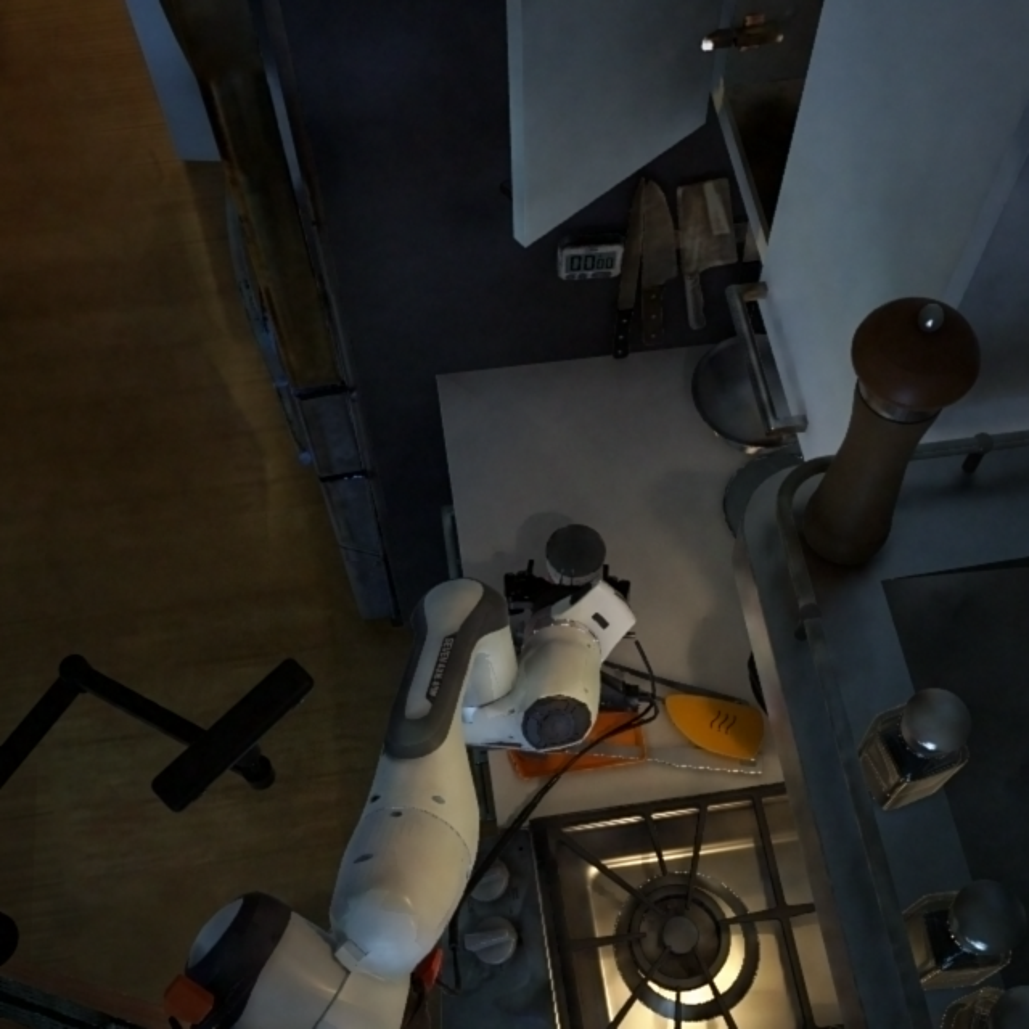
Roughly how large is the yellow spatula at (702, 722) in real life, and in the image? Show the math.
Actual size ~ 11.5 cm
Edges: (669, 714), (761, 737)
Apparent size = sqrt((761 - 669)**2 + (737 - 714)**2) = 95 px
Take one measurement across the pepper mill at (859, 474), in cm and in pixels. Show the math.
Actual size ~ 4.2 cm
Edges: (831, 463), (900, 490)
Apparent size = sqrt((900 - 831)**2 + (490 - 463)**2) = 74 px
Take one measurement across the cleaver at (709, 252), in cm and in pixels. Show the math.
Actual size ~ 7.4 cm
Edges: (680, 256), (736, 250)
Apparent size = sqrt((736 - 680)**2 + (256 - 250)**2) = 56 px
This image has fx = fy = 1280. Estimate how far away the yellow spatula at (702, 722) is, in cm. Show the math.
Distance = focal length * actual size / apparent size = 1280 * 11.5 / 95 = 154.9 cm
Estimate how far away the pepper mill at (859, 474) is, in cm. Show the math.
Distance = focal length * actual size / apparent size = 1280 * 4.2 / 74 = 72.6 cm
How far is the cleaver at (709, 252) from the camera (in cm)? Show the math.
Distance = focal length * actual size / apparent size = 1280 * 7.4 / 56 = 169.1 cm
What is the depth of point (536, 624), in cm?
140.0
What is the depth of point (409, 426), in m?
1.976
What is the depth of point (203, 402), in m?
2.932
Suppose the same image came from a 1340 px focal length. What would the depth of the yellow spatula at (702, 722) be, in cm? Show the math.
Distance = focal length * actual size / apparent size = 1340 * 11.5 / 95 = 162.2 cm
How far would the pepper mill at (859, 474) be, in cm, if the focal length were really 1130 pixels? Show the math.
Distance = focal length * actual size / apparent size = 1130 * 4.2 / 74 = 64.1 cm
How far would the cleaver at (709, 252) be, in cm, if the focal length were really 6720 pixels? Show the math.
Distance = focal length * actual size / apparent size = 6720 * 7.4 / 56 = 888.0 cm
